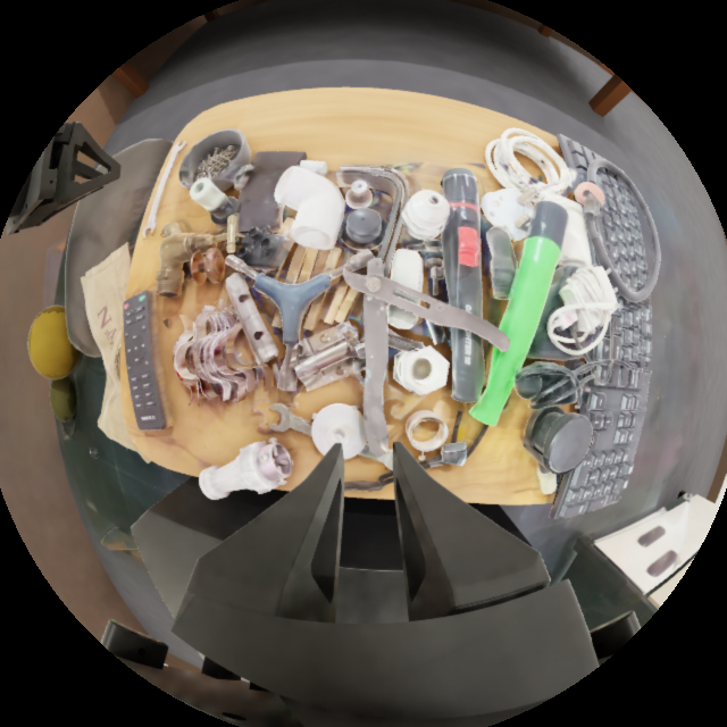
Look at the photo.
the metal bolt latch at pixel column 314, row 370–the point at column 395, row 603 distance: 28.4cm
depth of the point at column 350, row 337: 19.8cm
3D distance between the riveted metal strips at pixel column 373, row 328 and the point at column 409, row 83: 73.4cm
viewer distance to the point at column 510, row 214: 17.3cm
depth gap the point at column 395, row 603 vs the point at column 633, row 273: 4.8cm
depth offset the point at column 409, row 83 relative to the point at column 559, row 216: 25.1cm
estimated depth of the riveted metal strips at pixel column 373, row 328: 17.6cm
3D distance between the point at column 220, row 375 and the point at column 559, row 216: 29.8cm
